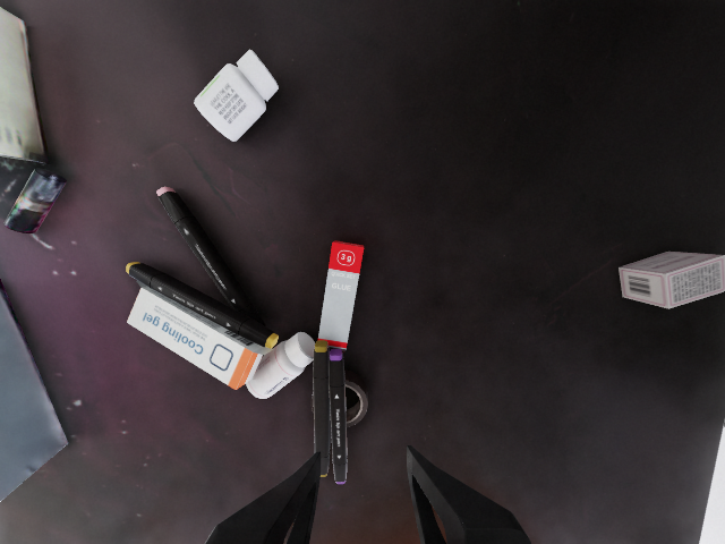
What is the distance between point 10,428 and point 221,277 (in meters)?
0.241

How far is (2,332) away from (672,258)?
1.994ft

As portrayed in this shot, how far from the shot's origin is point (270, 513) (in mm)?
77

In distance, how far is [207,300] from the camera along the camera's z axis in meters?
0.193

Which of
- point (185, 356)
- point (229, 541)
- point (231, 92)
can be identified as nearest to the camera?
point (229, 541)

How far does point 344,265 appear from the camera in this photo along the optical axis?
184 mm

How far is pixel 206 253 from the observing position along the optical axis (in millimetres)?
192

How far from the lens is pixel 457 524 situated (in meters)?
0.072

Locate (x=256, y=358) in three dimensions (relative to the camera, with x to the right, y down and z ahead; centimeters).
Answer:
(-8.9, 7.3, 18.7)

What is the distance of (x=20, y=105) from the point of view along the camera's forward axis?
175 millimetres

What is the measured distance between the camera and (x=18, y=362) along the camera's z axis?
21.3 cm

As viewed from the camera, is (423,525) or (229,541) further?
(423,525)

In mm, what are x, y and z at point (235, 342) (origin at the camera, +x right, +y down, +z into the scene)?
(-102, 57, 178)

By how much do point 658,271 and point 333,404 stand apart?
296 millimetres

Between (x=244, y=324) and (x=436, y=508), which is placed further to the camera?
(x=244, y=324)

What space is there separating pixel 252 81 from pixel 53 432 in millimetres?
396

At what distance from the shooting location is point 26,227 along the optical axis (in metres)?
0.191
